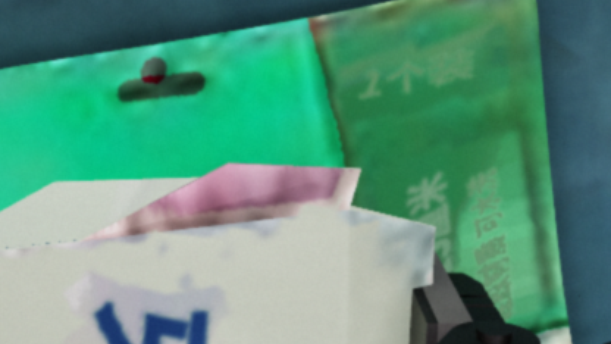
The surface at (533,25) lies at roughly 0.24 meters from the camera.
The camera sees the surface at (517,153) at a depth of 0.24 meters.
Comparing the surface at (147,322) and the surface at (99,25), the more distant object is the surface at (99,25).
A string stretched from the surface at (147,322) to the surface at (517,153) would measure 0.12 meters.
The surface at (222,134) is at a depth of 0.24 meters.
